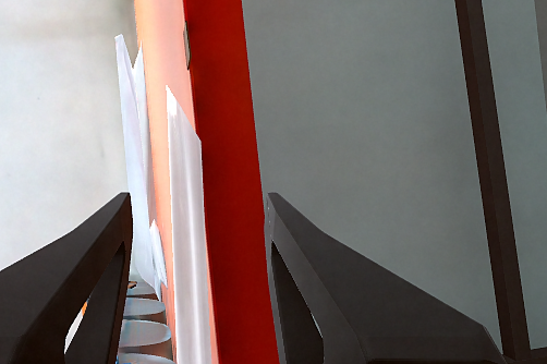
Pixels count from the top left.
How far to the left or right of where the gripper is pointing is the clear plastic bag at <185, 283>? 6 mm to the left
How far am I from the spot at pixel <160, 335>, measured at the fingertips? roughly 427 mm
My hand camera: how far up or down to the clear plastic bag at <185, 283> from my aim? 65 mm down
I'm teleoperating. How do I nudge the gripper in its own frame to get to the spot at pixel <156, 340>? 48 mm to the left / 344 mm down / 216 mm forward
If the gripper moves 60 mm in the direction it points, is it still short of the clear plastic bag at <185, 283>, or not? (Y/N) N
